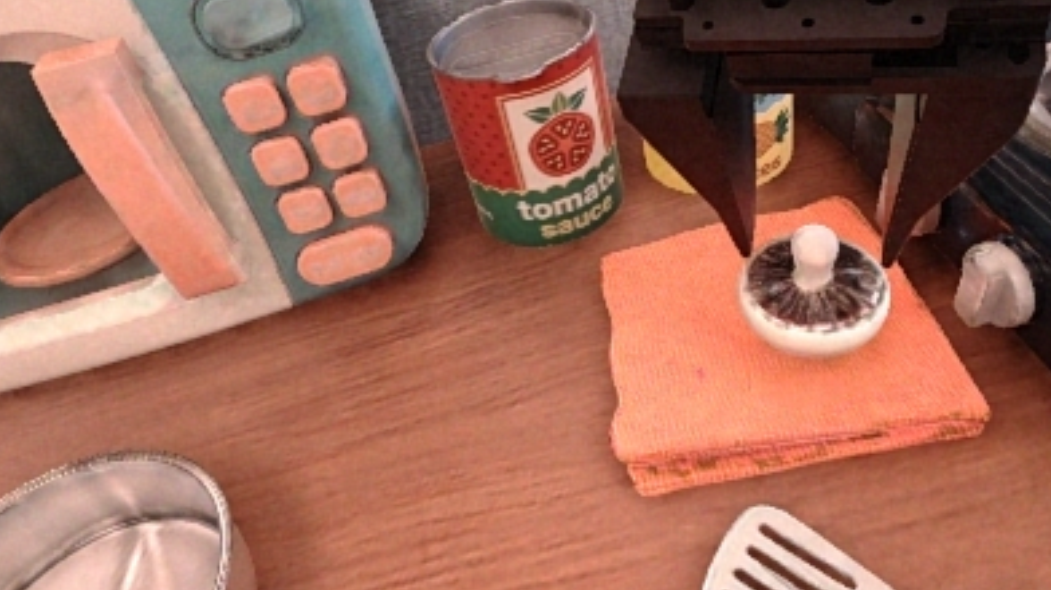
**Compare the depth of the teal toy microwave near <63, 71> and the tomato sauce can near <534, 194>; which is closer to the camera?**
teal toy microwave

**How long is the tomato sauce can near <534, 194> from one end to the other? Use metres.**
0.102

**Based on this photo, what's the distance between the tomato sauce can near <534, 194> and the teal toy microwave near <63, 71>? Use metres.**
0.159

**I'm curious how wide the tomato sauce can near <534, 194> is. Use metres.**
0.062

